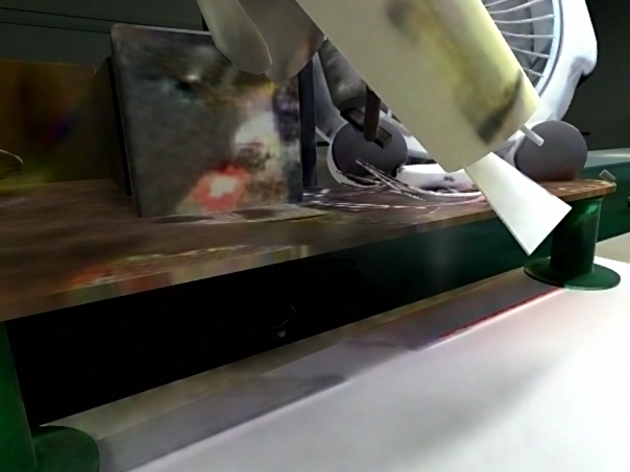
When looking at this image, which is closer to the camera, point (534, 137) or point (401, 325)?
point (534, 137)

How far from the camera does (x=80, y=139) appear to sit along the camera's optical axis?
0.434 meters

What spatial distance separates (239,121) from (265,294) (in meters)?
0.107

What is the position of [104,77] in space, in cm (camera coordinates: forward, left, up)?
(34.7, 15.5, 12.1)

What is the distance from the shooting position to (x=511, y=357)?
0.233 m

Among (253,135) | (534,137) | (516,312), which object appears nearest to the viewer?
(534,137)

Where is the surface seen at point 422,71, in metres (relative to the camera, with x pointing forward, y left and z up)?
(0.132, -0.035, 0.053)

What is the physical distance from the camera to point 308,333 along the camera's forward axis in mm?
308

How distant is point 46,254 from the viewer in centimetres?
18.9

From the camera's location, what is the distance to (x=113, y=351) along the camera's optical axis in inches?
11.96

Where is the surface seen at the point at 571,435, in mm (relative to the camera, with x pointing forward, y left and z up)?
(172, -111, -86)

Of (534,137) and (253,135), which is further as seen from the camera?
(253,135)

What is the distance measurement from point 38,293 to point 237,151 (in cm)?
14.4

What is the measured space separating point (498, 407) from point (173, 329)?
0.759 ft

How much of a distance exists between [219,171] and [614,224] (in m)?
0.575

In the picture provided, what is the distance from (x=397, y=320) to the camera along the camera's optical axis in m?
0.289

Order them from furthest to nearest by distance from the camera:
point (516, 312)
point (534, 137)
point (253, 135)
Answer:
point (516, 312)
point (253, 135)
point (534, 137)

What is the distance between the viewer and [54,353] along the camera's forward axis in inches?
12.09

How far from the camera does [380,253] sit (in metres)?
0.484

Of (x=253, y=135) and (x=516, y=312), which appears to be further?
(x=516, y=312)

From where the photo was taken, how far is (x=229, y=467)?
176mm

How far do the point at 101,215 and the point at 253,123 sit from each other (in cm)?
10.2

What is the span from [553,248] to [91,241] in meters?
0.338
